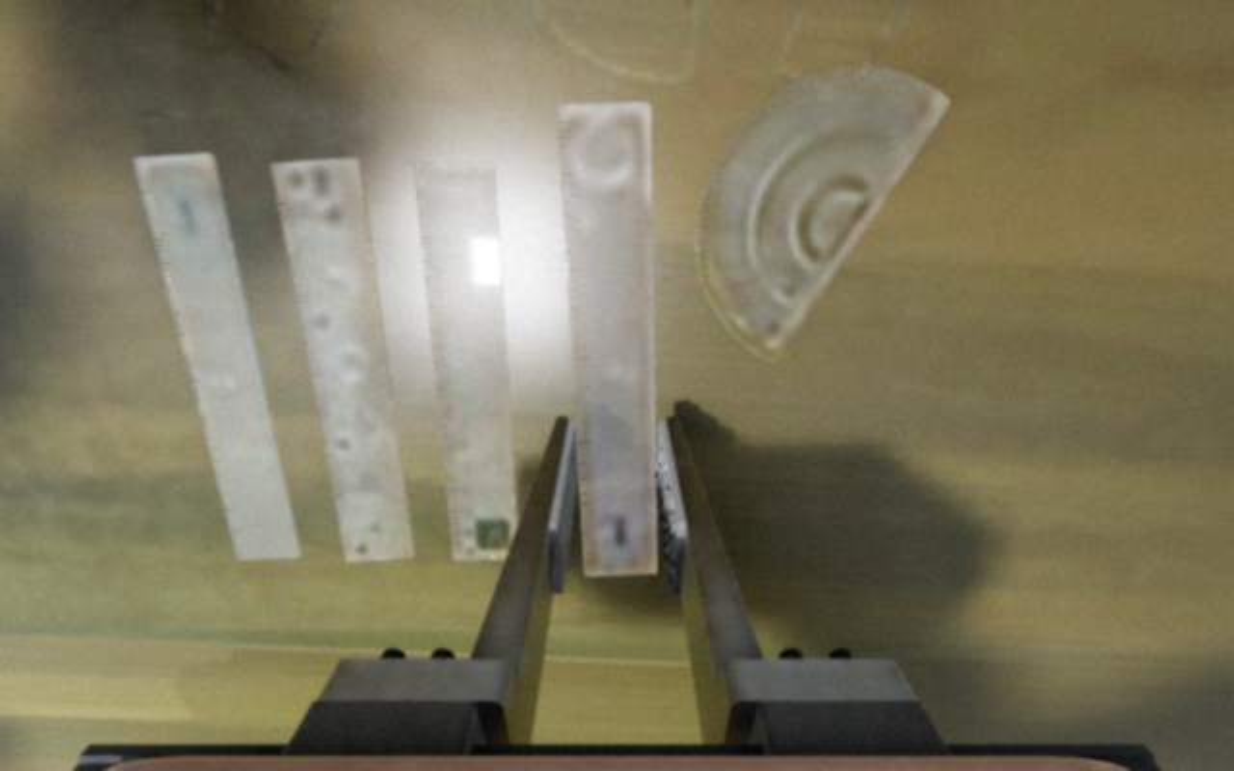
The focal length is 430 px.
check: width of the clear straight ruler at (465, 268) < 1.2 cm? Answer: Nope.
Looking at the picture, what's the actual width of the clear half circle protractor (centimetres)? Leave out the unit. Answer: 5.9
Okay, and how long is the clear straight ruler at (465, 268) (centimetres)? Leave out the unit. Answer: 15.8
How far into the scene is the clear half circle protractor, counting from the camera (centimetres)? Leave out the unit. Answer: 15.7
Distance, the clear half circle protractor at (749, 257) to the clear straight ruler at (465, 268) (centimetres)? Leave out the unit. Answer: 10.4
